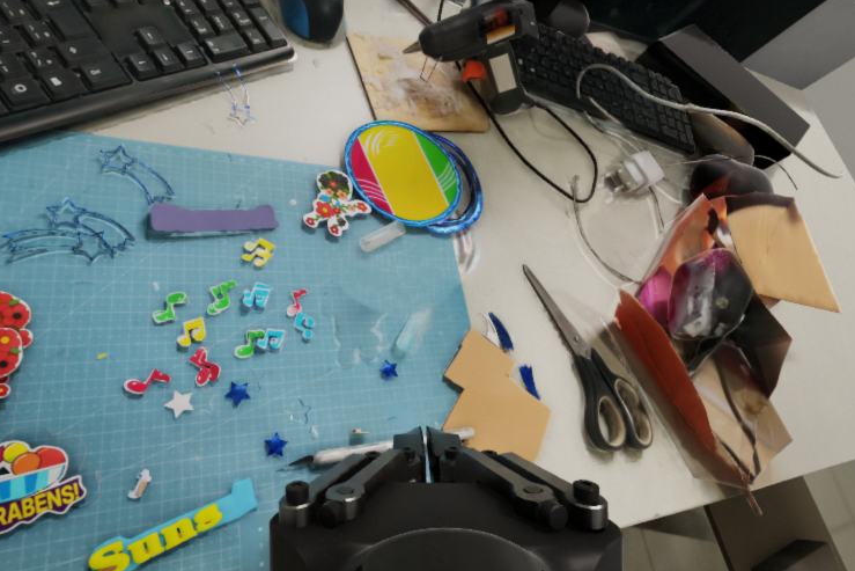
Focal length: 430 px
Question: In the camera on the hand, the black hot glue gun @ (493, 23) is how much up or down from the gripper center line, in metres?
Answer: up 0.328

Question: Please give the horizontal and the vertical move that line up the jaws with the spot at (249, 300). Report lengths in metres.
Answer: left 0.115, then up 0.069

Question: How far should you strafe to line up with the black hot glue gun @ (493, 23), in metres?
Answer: right 0.073

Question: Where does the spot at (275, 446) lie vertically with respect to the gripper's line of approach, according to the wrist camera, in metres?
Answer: down 0.021

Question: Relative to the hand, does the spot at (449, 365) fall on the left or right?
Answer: right

